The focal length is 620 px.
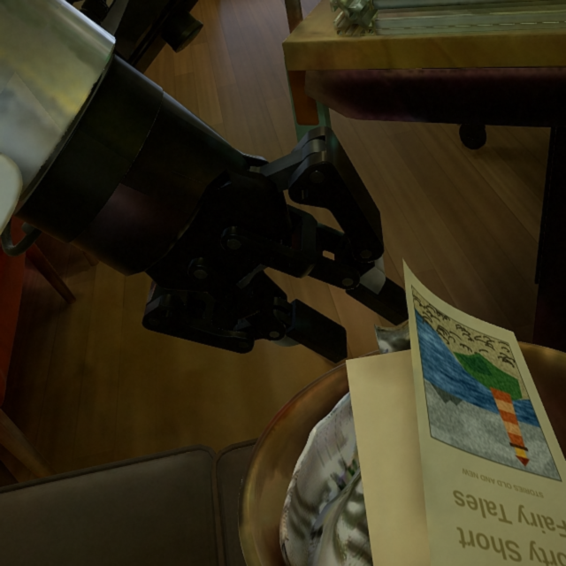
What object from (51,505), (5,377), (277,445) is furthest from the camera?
(5,377)

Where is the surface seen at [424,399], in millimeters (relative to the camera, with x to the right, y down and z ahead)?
(79, 65, 348)

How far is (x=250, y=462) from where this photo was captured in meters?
0.44

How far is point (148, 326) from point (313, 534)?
23.3cm

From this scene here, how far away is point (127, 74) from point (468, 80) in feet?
1.31

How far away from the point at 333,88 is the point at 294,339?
0.36 meters

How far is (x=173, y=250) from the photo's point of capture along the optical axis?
28.2cm

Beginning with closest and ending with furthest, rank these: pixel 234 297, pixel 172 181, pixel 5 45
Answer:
1. pixel 5 45
2. pixel 172 181
3. pixel 234 297

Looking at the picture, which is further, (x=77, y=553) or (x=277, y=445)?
(x=77, y=553)

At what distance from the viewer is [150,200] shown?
236 millimetres

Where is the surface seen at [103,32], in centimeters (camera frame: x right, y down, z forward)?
(-6.7, -9.4, 23.4)

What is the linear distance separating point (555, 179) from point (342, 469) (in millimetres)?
345

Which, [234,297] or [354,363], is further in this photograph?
[354,363]

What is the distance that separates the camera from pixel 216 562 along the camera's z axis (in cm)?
53.7

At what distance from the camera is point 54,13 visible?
0.22 meters

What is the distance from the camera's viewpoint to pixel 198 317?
1.090 ft

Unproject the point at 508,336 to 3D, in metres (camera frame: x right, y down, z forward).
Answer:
(0.164, 0.039, 0.455)

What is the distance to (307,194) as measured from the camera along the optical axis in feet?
0.84

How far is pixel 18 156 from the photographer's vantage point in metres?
0.21

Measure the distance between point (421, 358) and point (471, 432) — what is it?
50 mm

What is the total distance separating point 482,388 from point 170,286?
214mm

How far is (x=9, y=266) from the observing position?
1105mm

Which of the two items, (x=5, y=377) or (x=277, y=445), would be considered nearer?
(x=277, y=445)
